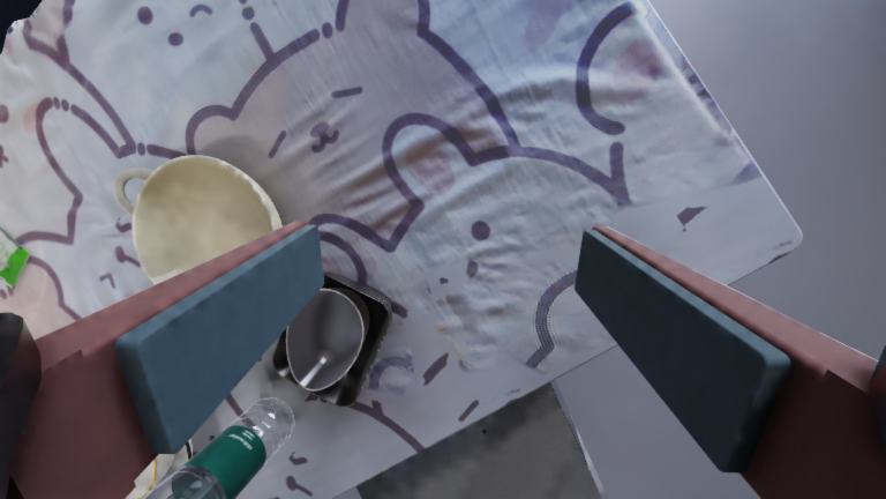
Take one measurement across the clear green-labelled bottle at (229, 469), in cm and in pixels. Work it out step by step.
Real size ≈ 5.8 cm
Edge pixels: (208, 443), (244, 487)
Apparent size = √((244 - 208)² + (487 - 443)²) = 57 px
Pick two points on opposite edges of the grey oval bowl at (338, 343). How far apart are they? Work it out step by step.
Real size ≈ 11.3 cm
Edge pixels: (293, 376), (362, 298)
Apparent size = √((362 - 293)² + (376 - 298)²) = 104 px
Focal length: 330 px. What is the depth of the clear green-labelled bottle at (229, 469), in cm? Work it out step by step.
Depth = focal length · real size / apparent size = 330 · 5.8 / 57 = 33.6 cm
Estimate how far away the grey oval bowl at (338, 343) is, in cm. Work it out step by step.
Depth = focal length · real size / apparent size = 330 · 11.3 / 104 = 35.9 cm
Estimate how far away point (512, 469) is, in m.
0.761
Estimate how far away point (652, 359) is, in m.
0.062
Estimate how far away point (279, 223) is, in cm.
34.5
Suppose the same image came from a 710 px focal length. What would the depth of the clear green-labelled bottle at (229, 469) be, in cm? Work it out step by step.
Depth = focal length · real size / apparent size = 710 · 5.8 / 57 = 72.2 cm
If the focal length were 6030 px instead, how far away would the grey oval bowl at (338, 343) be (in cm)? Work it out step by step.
Depth = focal length · real size / apparent size = 6030 · 11.3 / 104 = 655.2 cm
